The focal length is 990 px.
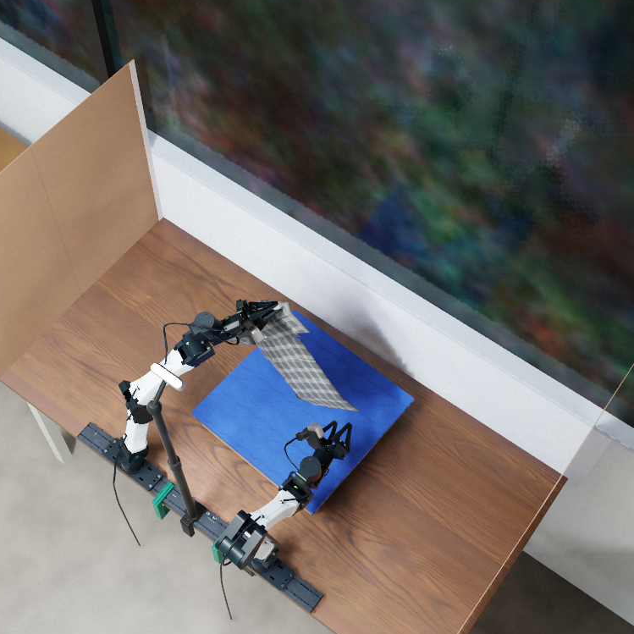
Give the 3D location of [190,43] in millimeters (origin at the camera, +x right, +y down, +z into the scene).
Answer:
(-355, -765, 2760)

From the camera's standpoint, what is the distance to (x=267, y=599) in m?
3.61

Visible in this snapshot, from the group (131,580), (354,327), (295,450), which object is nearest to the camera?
(295,450)

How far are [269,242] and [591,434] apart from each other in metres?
1.16

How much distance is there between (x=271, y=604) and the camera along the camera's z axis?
359.9 centimetres

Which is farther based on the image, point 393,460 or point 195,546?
point 195,546

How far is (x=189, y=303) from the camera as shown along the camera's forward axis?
11.089ft

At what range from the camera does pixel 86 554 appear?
3.67m

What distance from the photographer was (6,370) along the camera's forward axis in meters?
3.23

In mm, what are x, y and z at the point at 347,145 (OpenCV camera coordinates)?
(82, -460, 2644)

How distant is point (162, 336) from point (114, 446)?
431 millimetres

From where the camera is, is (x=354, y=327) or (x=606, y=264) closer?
(x=606, y=264)

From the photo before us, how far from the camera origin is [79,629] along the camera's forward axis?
11.610ft

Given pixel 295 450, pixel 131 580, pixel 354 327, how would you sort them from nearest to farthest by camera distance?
pixel 295 450 → pixel 354 327 → pixel 131 580

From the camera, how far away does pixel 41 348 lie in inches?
129.07

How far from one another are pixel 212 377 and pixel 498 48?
1576mm

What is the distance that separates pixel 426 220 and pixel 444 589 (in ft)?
3.58

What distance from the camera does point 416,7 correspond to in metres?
2.12

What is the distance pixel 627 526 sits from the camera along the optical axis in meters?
3.08

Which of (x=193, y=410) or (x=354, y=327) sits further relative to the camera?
(x=354, y=327)

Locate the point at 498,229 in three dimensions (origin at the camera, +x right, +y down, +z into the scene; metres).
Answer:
(0.459, -0.221, 2.503)

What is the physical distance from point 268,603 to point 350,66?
2.06 meters

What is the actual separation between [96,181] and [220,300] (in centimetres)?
59.7
